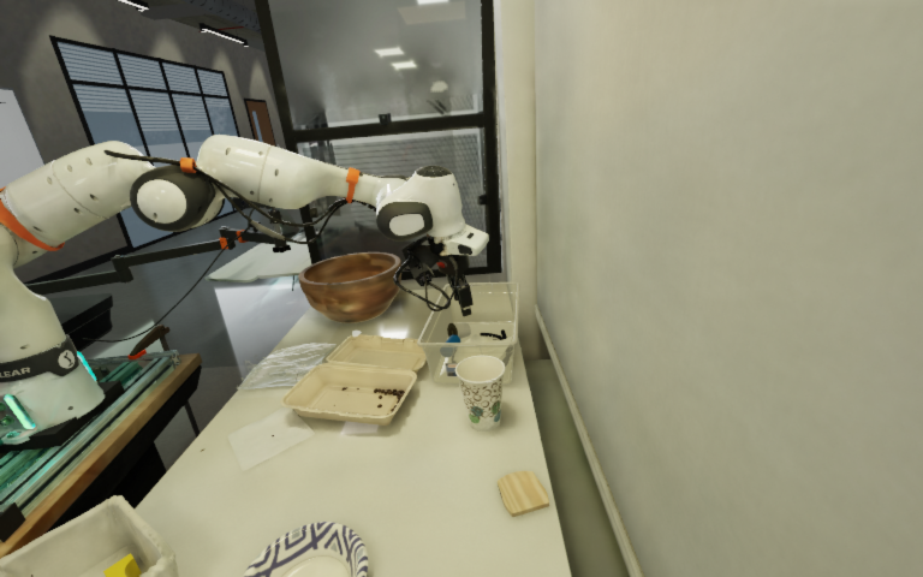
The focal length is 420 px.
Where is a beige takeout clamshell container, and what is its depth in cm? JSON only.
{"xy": [364, 361], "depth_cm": 99.5}
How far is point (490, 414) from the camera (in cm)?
74.2
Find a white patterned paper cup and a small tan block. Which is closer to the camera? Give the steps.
White patterned paper cup: pixel (477, 394), depth: about 71.9 cm
Small tan block: pixel (529, 497), depth: about 60.9 cm
Comparison: 60.9 < 71.9
Answer: small tan block
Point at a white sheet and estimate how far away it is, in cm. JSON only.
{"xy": [273, 427], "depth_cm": 81.6}
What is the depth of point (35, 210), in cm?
66.7
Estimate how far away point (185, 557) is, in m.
0.57
